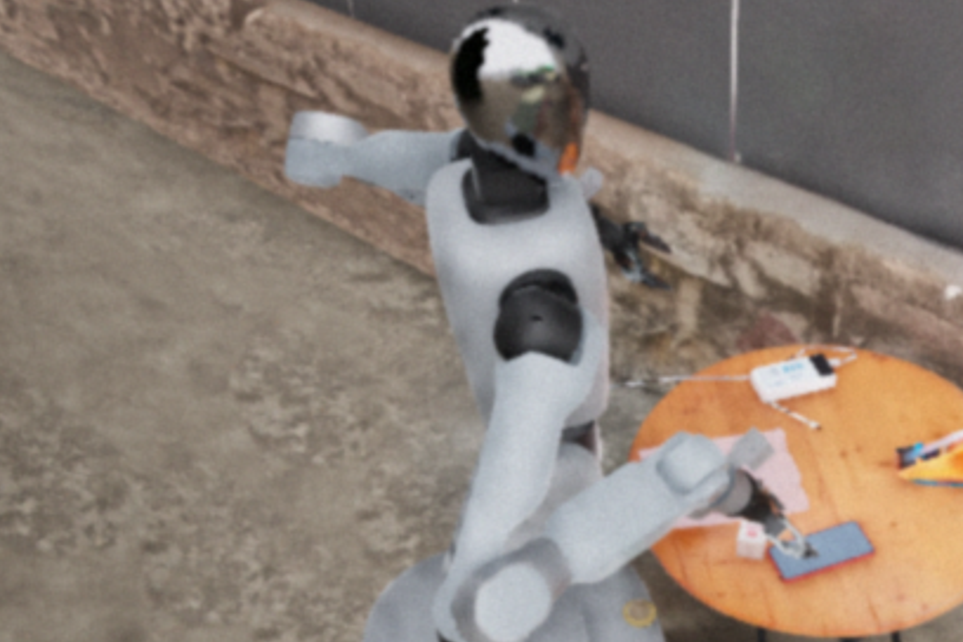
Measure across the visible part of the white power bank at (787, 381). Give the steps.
Actual size: about 12.5 cm
Edges: (752, 370), (816, 390)
Size in pixels = sqrt((816 - 752)^2 + (390 - 370)^2) = 67 px
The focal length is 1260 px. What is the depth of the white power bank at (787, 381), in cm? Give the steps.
Depth = focal length * actual size / size in pixels = 1260 * 12.5 / 67 = 235.1 cm
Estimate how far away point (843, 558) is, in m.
2.041
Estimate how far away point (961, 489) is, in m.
2.156
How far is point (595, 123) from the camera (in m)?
2.965
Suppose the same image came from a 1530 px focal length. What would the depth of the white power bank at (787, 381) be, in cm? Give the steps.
Depth = focal length * actual size / size in pixels = 1530 * 12.5 / 67 = 285.4 cm
